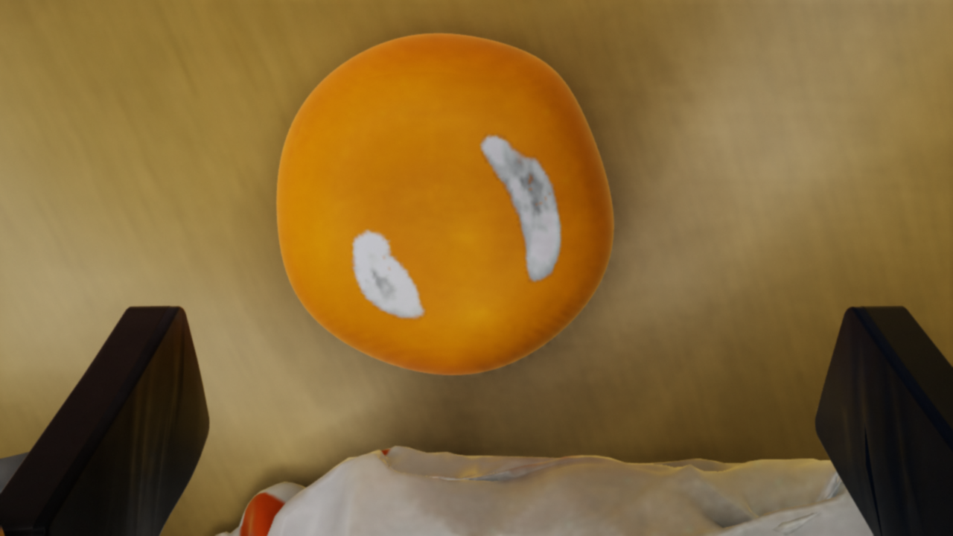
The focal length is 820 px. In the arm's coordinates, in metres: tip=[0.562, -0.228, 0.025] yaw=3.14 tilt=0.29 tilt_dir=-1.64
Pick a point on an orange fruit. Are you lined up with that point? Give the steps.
Orange fruit: at (456, 214)
Where the gripper would land: (496, 244)
Offset right in the image ≈ -0.008 m
Offset up in the image ≈ 0.006 m
Image right, in the arm's axes = (cos(yaw), sin(yaw)) = (cos(3.14), sin(3.14)) = (-1.000, 0.002)
Image up, in the arm's axes = (-sin(yaw), cos(yaw)) = (-0.002, -1.000)
Move = offset right × image right + offset up × image up = -0.008 × (-1.000, 0.002) + 0.006 × (-0.002, -1.000) = (0.008, -0.006) m
Goal = tip + move = (0.562, -0.228) + (0.008, -0.006) = (0.570, -0.234) m
Length of the move = √(0.008² + (-0.006)²) = 0.010 m
Lined up (within 0.02 m)? 0.010 < 0.02, so yes
